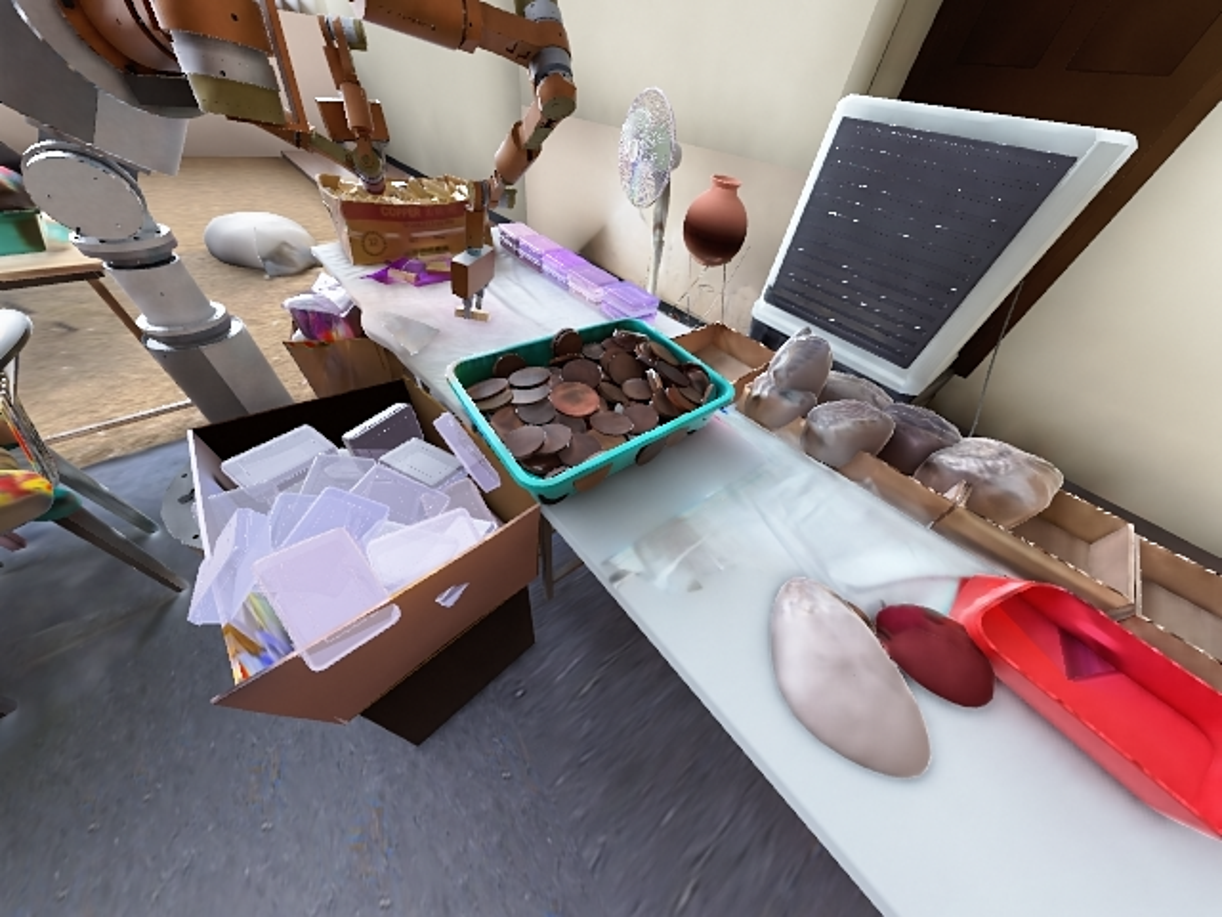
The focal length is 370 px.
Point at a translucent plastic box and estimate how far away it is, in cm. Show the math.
Position in the image: (319, 616)
Edges: (295, 544), (357, 647)
Apparent size = sqrt((357 - 295)^2 + (647 - 544)^2) = 120 px
True size ≈ 15.2 cm
Depth = focal length * true size / apparent size = 370 * 15.2 / 120 = 46.9 cm
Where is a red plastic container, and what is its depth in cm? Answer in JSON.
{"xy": [1022, 625], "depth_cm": 55.9}
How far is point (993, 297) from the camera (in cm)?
114.2
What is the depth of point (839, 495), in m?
0.718
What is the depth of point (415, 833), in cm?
83.3
